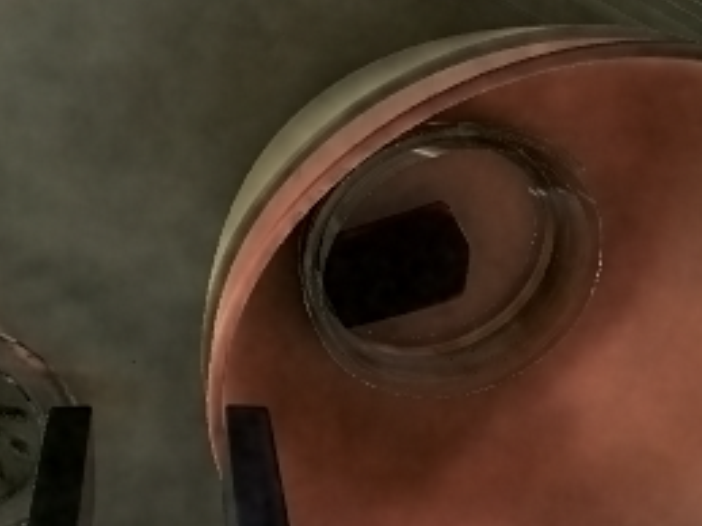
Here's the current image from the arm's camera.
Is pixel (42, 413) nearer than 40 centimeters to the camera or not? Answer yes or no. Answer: yes
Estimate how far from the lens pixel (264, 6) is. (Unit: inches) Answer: 7.3 inches
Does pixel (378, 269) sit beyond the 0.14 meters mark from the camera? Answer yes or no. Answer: yes
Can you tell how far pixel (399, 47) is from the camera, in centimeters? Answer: 20.3 centimeters
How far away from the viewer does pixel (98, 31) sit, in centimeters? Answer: 17.5 centimeters
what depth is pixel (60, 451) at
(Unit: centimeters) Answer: 9.1 centimeters
